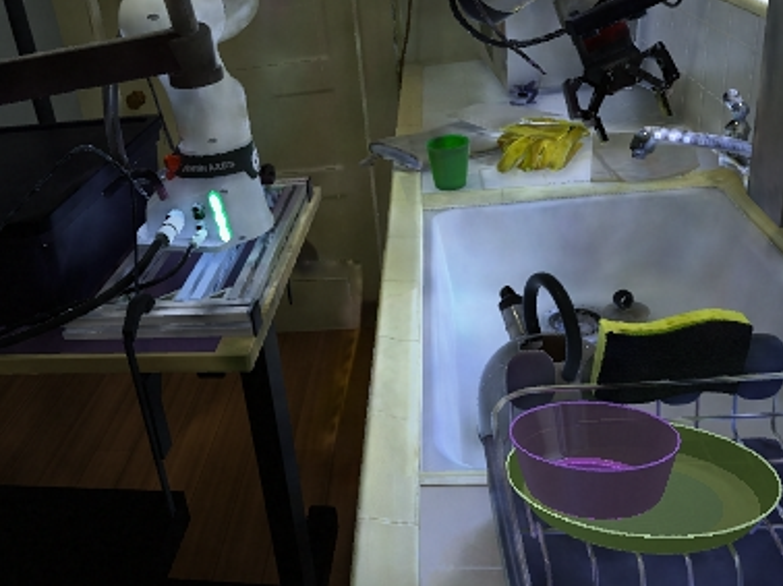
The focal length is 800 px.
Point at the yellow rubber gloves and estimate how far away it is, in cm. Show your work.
Location: (514, 143)
Edges: (499, 145), (582, 145)
Span in the image = 582 − 499 = 83 px
True span ≈ 15.1 cm
Distance from the camera = focal length × true span ÷ span in the image = 800 × 15.1 ÷ 83 = 145.5 cm
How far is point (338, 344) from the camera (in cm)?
279.5
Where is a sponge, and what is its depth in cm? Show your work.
Location: (728, 348)
Edges: (669, 317), (673, 378)
Span in the image = √((673 − 669)² + (378 − 317)²) = 61 px
True span ≈ 5.1 cm
Distance from the camera = focal length × true span ÷ span in the image = 800 × 5.1 ÷ 61 = 66.9 cm
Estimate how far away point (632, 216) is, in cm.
136.1
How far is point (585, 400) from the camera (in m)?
0.683
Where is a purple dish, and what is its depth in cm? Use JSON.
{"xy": [572, 471], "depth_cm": 56.3}
